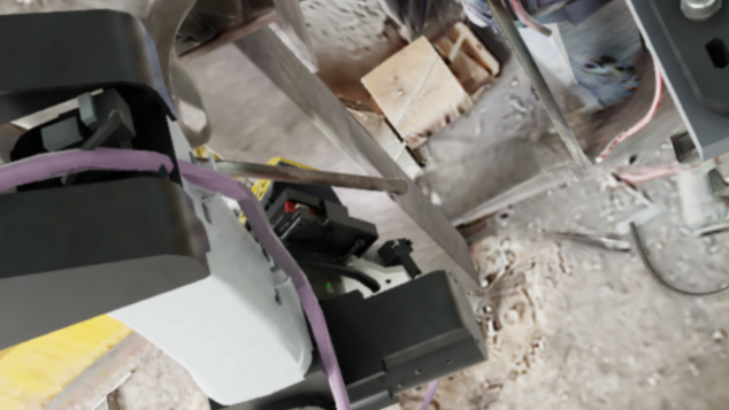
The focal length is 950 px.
Looking through the camera, the black grinder cord at pixel x=693, y=296 is about 119 centimetres away.
Between the light tan block at pixel x=424, y=85 and point x=248, y=146, the distance is 62 centimetres.
Point x=28, y=187 appears at a camera distance of 31 centimetres.
